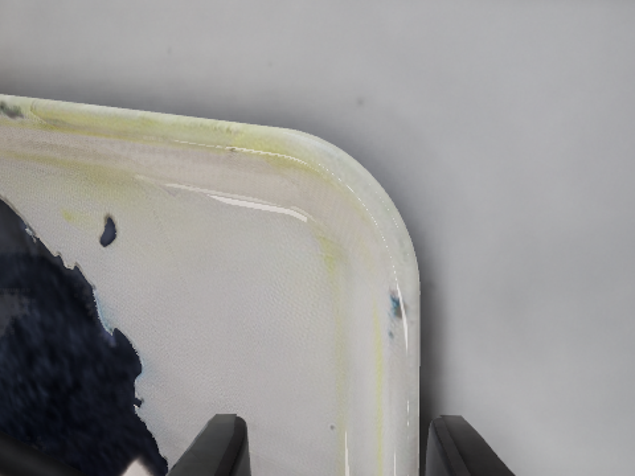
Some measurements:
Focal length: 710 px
distance from camera to point [252, 109]?
A: 0.141 m
B: 0.279 m
-> A
What's the camera depth reading for point [39, 135]?
A: 0.040 m
B: 0.166 m
C: 0.336 m
D: 0.082 m
-> B
Does point [261, 369] sit beyond the 0.07 m mark from the camera?
A: No
B: Yes
-> B
Guess how far point [458, 249] is from the lens.
A: 0.236 m
B: 0.126 m
-> B
How far apart are point [582, 191] and point [252, 109] in real space, point to point?
A: 0.044 m
B: 0.021 m
C: 0.031 m
D: 0.065 m
-> D
